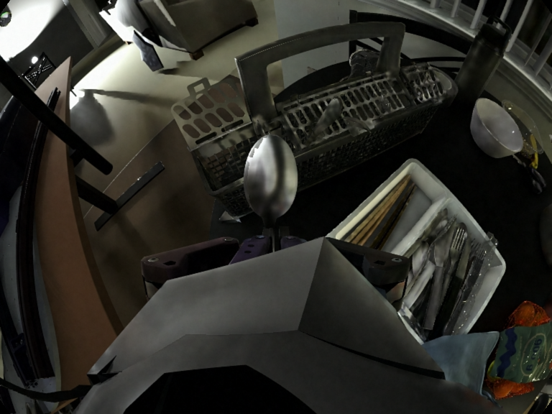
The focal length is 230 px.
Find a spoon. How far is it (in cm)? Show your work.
Location: (264, 177)
Edges: (270, 133), (270, 227)
Apparent size = 227 - 133 = 94 px
Actual size ≈ 6.8 cm
Distance = focal length × actual size / apparent size = 230 × 6.8 / 94 = 16.6 cm
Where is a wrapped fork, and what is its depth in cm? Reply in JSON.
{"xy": [466, 306], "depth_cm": 26.4}
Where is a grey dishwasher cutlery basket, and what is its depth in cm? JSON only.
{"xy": [257, 122], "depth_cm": 29.7}
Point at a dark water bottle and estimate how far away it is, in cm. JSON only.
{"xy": [469, 75], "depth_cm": 37.5}
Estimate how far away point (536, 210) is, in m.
0.32
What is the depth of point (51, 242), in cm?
22.5
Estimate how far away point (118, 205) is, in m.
1.30
